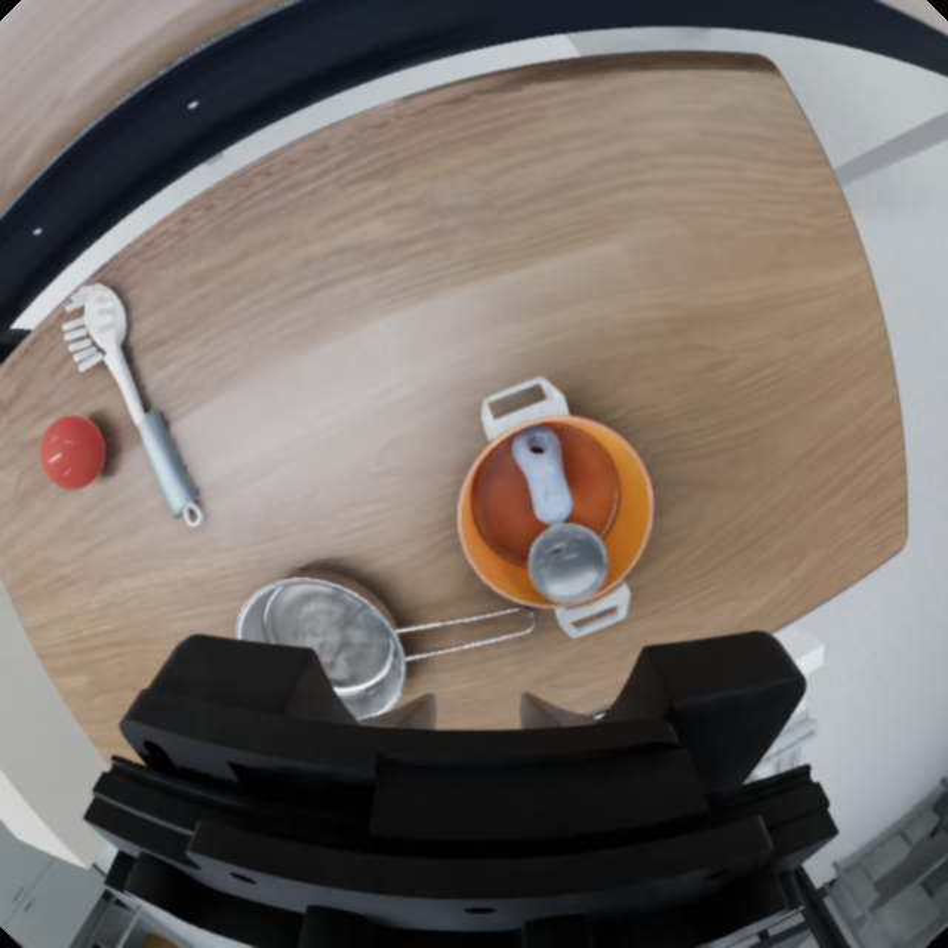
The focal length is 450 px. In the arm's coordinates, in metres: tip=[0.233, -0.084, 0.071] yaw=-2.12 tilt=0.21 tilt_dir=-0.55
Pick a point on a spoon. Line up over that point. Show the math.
Spoon: at (566, 563)
Spot straight below the gripper: (477, 618)
Gap right in the picture ≈ 0.042 m
Gap up in the picture ≈ 0.027 m
Picture right, in the arm's axes = (cos(yaw), sin(yaw)) = (cos(-2.12), sin(-2.12)) = (-0.522, -0.853)
Picture up, in the arm's axes = (-sin(yaw), cos(yaw)) = (0.853, -0.522)
Move = gap right × picture right + gap up × picture up = 0.042 × (-0.522, -0.853) + 0.027 × (0.853, -0.522) = (0.001, -0.050) m
New position = tip + move = (0.233, -0.084) + (0.001, -0.050) = (0.234, -0.134) m
Length of the move = √(0.001² + (-0.050)²) = 0.050 m
Lined up before the move (within 0.02 m)? 0.050 ≥ 0.02, so no
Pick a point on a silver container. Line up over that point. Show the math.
Silver container: at (319, 602)
Spot straight below the gripper: (477, 618)
Gap right in the picture ≈ -0.089 m
Gap up in the picture ≈ -0.006 m (measured parallel to the ground, though from here the point appears above the landing spot)
Picture right, in the arm's axes = (cos(yaw), sin(yaw)) = (cos(-2.12), sin(-2.12)) = (-0.522, -0.853)
Picture up, in the arm's axes = (-sin(yaw), cos(yaw)) = (0.853, -0.522)
Move = gap right × picture right + gap up × picture up = -0.089 × (-0.522, -0.853) + (-0.006) × (0.853, -0.522) = (0.041, 0.079) m
New position = tip + move = (0.233, -0.084) + (0.041, 0.079) = (0.274, -0.005) m
Length of the move = √(0.041² + 0.079²) = 0.089 m
Lined up before the move (within 0.02 m)? 0.089 ≥ 0.02, so no
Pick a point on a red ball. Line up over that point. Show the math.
Red ball: at (79, 454)
Spot straight below the gripper: (477, 618)
Gap right in the picture ≈ -0.226 m
Gap up in the picture ≈ 0.086 m
Picture right, in the arm's axes = (cos(yaw), sin(yaw)) = (cos(-2.12), sin(-2.12)) = (-0.522, -0.853)
Picture up, in the arm's axes = (-sin(yaw), cos(yaw)) = (0.853, -0.522)
Move = gap right × picture right + gap up × picture up = -0.226 × (-0.522, -0.853) + 0.086 × (0.853, -0.522) = (0.191, 0.148) m
New position = tip + move = (0.233, -0.084) + (0.191, 0.148) = (0.424, 0.064) m
Length of the move = √(0.191² + 0.148²) = 0.242 m
Lined up before the move (within 0.02 m)? 0.242 ≥ 0.02, so no
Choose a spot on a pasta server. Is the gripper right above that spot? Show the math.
Pasta server: at (174, 483)
Spot straight below the gripper: (477, 618)
Gap right in the picture ≈ -0.169 m
Gap up in the picture ≈ 0.064 m
Picture right, in the arm's axes = (cos(yaw), sin(yaw)) = (cos(-2.12), sin(-2.12)) = (-0.522, -0.853)
Picture up, in the arm's axes = (-sin(yaw), cos(yaw)) = (0.853, -0.522)
Move = gap right × picture right + gap up × picture up = -0.169 × (-0.522, -0.853) + 0.064 × (0.853, -0.522) = (0.143, 0.111) m
New position = tip + move = (0.233, -0.084) + (0.143, 0.111) = (0.376, 0.027) m
Length of the move = √(0.143² + 0.111²) = 0.181 m
Lined up (within 0.02 m)? 0.181 ≥ 0.02, so no
